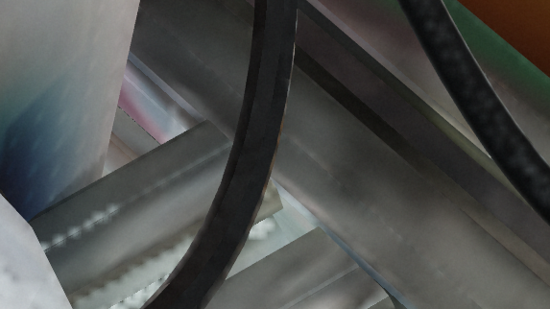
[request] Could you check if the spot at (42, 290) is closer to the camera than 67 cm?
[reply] yep
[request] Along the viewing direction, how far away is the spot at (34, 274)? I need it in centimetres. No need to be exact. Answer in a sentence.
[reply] From where the picture was taken, the spot at (34, 274) is about 37 cm away.
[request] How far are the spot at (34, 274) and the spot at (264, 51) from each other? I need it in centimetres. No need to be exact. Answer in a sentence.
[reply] The distance separating the spot at (34, 274) and the spot at (264, 51) is roughly 23 cm.
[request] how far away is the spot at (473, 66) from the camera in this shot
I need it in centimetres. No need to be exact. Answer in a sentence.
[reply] From where the picture was taken, the spot at (473, 66) is about 66 cm away.
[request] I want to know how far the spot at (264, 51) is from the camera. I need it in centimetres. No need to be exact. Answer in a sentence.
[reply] The camera is separated from the spot at (264, 51) by 60 cm.
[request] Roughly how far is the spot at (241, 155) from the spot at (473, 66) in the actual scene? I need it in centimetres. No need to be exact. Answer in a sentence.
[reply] Measured point to point, the spot at (241, 155) and the spot at (473, 66) are 8 cm apart.
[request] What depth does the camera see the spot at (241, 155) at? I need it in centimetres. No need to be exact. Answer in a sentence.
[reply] The spot at (241, 155) sits 59 cm from the camera.
